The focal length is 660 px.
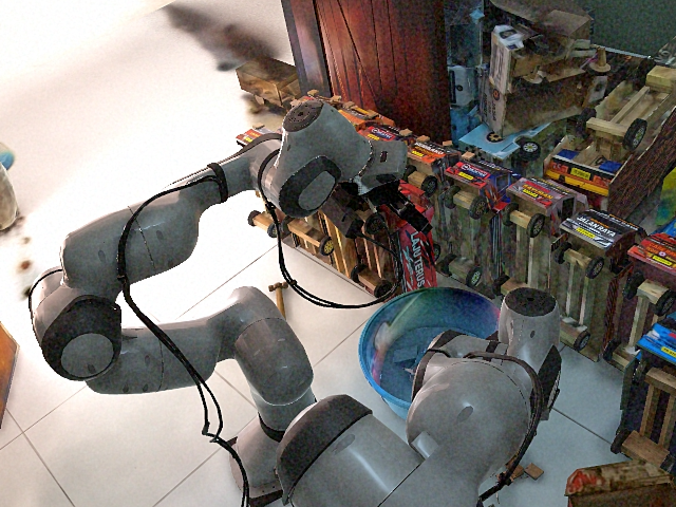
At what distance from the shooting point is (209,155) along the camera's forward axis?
2.299 meters

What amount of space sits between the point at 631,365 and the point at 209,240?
1.224 metres

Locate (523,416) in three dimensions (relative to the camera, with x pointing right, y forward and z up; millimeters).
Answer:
(179, 639, -158)

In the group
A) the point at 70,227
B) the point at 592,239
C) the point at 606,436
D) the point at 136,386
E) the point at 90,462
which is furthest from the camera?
the point at 70,227

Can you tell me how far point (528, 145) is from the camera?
5.257 feet

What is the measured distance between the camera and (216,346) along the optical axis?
106.8cm

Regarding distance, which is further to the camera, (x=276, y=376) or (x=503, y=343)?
(x=276, y=376)

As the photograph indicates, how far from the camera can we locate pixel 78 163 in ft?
7.921

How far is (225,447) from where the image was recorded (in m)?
1.144

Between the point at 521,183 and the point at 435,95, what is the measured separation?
0.390 meters

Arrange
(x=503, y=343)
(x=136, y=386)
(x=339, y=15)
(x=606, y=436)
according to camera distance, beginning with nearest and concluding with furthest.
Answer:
(x=503, y=343) < (x=136, y=386) < (x=606, y=436) < (x=339, y=15)

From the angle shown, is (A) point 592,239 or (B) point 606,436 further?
(B) point 606,436

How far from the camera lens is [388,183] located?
111.3 centimetres

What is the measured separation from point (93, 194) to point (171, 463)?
1.158 metres

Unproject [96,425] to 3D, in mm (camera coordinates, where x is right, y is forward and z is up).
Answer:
(-555, 1516, -394)

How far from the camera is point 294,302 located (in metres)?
1.696

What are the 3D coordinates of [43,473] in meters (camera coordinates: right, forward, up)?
(-0.644, 1.444, -0.482)

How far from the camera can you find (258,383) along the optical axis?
1.065m

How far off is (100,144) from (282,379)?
1.760 meters

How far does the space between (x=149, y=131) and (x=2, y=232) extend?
0.644 m

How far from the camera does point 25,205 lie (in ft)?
7.435

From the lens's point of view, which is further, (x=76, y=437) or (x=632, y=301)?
(x=76, y=437)

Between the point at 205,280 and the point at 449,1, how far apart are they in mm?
1116
